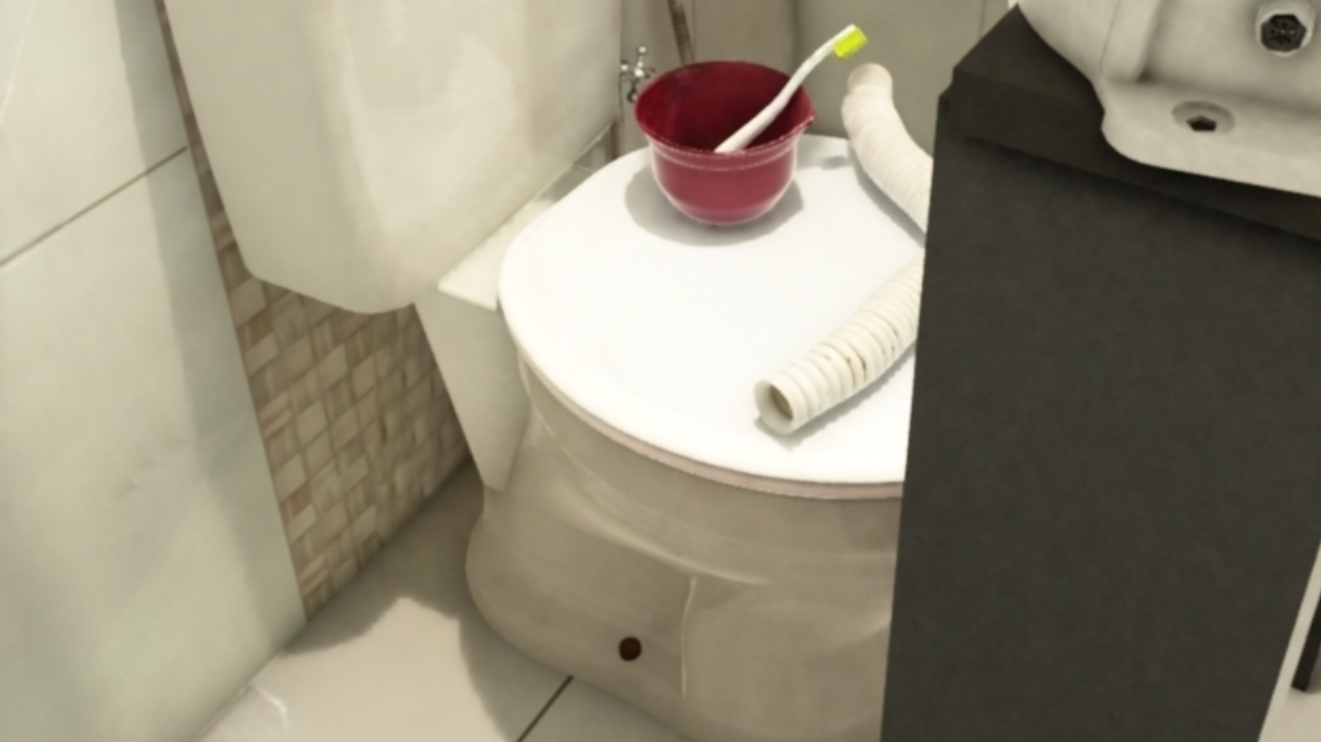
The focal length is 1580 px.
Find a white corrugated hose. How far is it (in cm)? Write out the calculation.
Pixel: (893, 311)
Edge pixels: (837, 326), (877, 376)
Size in pixels = √((877 − 837)² + (376 − 326)²) = 64 px
True size ≈ 4.2 cm
Distance from the camera = focal length × true size / size in pixels = 1580 × 4.2 / 64 = 103.7 cm
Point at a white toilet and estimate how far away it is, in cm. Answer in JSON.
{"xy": [358, 119], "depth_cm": 104.1}
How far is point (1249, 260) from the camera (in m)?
0.45
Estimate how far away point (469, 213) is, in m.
1.20
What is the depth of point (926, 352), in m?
0.53
